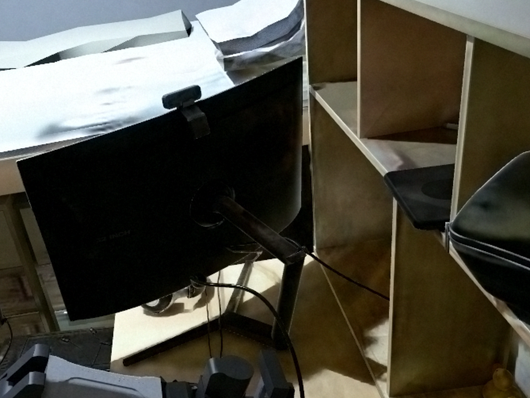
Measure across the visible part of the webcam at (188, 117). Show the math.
Physical size ~ 10.4 cm
Endpoints: (179, 89), (195, 138)
Size in pixels = sqrt((195 - 179)**2 + (138 - 89)**2) = 52 px
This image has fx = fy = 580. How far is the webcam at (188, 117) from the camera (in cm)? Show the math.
Depth = focal length * physical size / size in pixels = 580 * 10.4 / 52 = 116.0 cm
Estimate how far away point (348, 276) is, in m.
1.523
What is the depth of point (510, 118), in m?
0.660
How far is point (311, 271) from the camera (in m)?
1.601
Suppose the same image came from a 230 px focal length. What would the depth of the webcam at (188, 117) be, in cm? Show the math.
Depth = focal length * physical size / size in pixels = 230 * 10.4 / 52 = 46.0 cm
